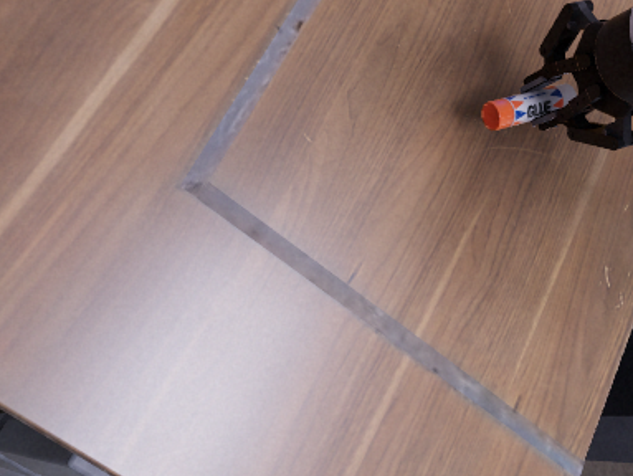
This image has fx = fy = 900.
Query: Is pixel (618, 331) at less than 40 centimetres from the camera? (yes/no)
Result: No.
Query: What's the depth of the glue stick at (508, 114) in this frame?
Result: 80.5 centimetres.
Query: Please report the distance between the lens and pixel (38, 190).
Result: 67.3 centimetres.
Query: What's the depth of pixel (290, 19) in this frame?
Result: 79.8 centimetres.
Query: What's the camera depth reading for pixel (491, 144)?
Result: 87.8 centimetres.
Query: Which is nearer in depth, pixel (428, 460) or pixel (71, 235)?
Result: Pixel (71, 235).
